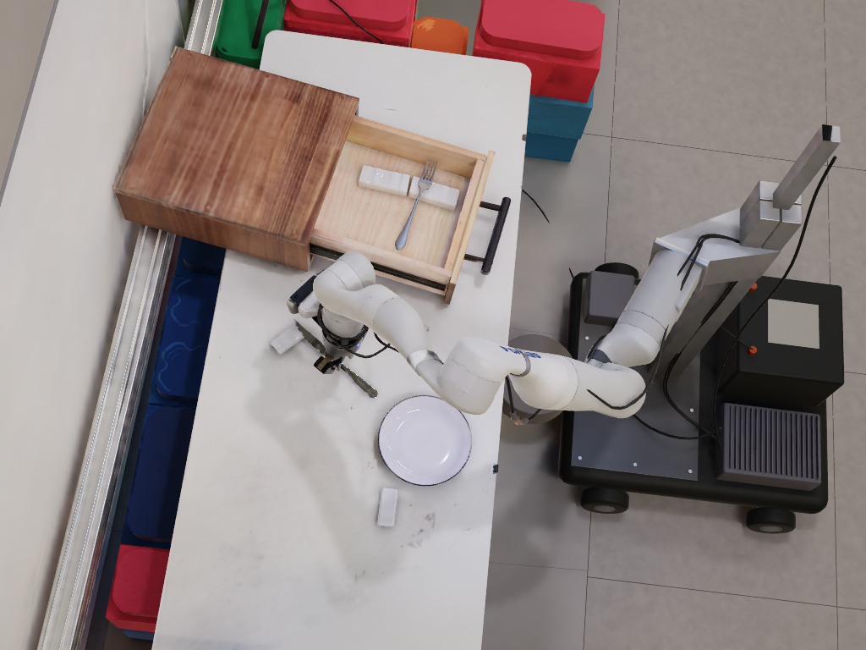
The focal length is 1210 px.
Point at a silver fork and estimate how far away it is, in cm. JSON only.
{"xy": [402, 244], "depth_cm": 250.2}
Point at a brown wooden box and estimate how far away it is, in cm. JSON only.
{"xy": [293, 205], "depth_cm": 239.5}
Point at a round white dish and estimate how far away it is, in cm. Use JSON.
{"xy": [424, 435], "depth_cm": 237.4}
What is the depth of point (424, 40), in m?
2.972
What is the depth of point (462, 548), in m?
2.311
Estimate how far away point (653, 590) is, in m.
2.858
